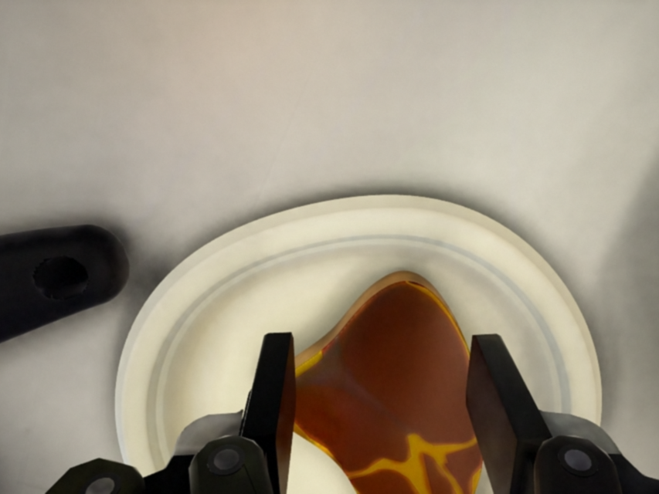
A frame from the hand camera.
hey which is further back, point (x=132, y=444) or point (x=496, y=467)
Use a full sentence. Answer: Between point (x=132, y=444) and point (x=496, y=467), the one lying at greater depth is point (x=132, y=444).
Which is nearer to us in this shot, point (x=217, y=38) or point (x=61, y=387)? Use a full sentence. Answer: When point (x=217, y=38) and point (x=61, y=387) are compared by distance to the camera, the closer is point (x=217, y=38).
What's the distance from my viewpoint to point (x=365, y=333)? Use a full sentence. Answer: Judging by eye, point (x=365, y=333) is 16.5 centimeters from the camera.
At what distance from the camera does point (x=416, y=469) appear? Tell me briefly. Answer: Point (x=416, y=469) sits 17.7 centimeters from the camera.
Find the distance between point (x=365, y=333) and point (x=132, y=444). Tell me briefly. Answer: Going straight from point (x=365, y=333) to point (x=132, y=444) covers 8.2 centimeters.
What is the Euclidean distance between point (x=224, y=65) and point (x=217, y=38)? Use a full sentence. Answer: The real-world distance between point (x=224, y=65) and point (x=217, y=38) is approximately 0.8 centimeters.
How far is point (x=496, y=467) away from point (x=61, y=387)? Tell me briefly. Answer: The distance separating point (x=496, y=467) and point (x=61, y=387) is roughly 14.7 centimeters.
